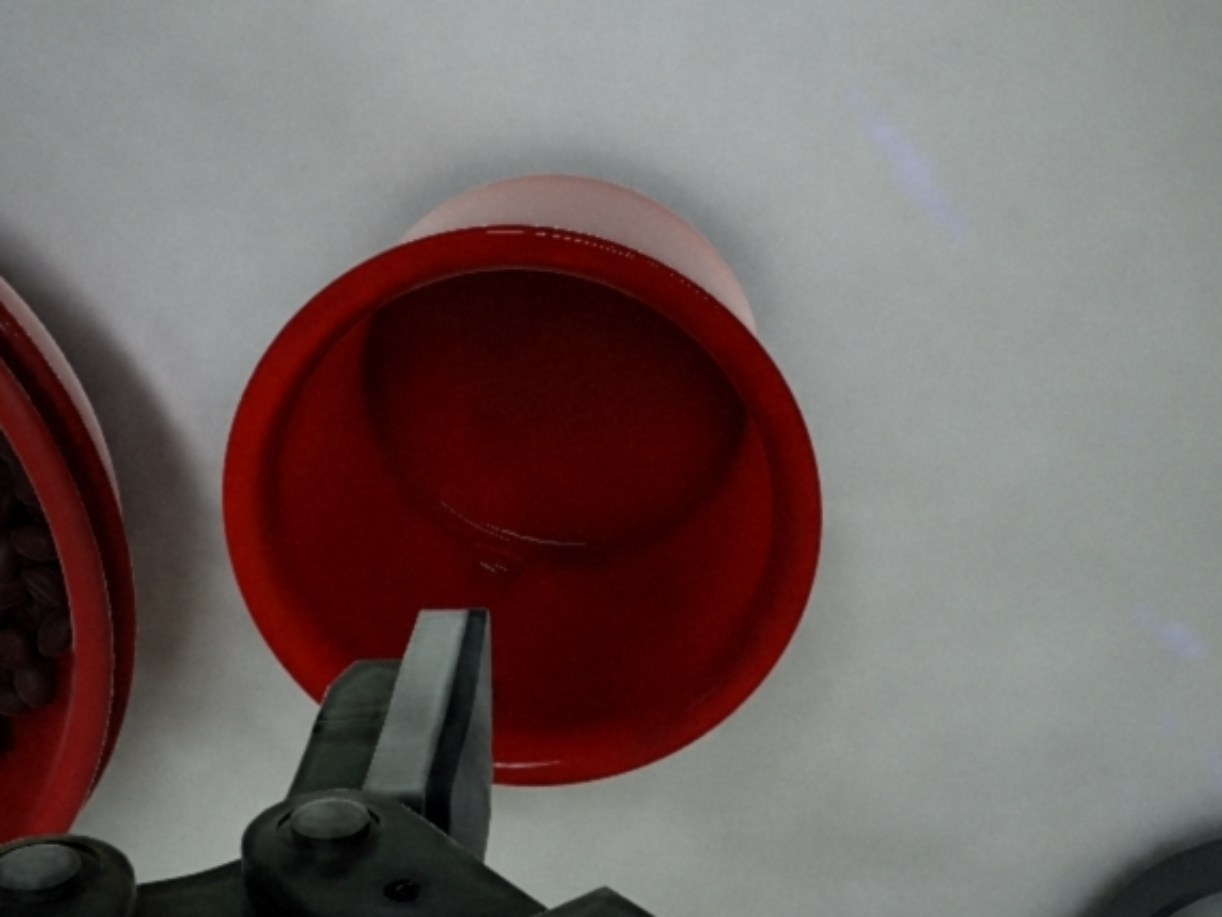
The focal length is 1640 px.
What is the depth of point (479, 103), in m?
0.306
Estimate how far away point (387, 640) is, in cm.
28.1
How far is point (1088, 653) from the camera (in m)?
0.346
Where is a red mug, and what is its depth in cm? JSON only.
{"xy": [558, 321], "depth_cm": 31.9}
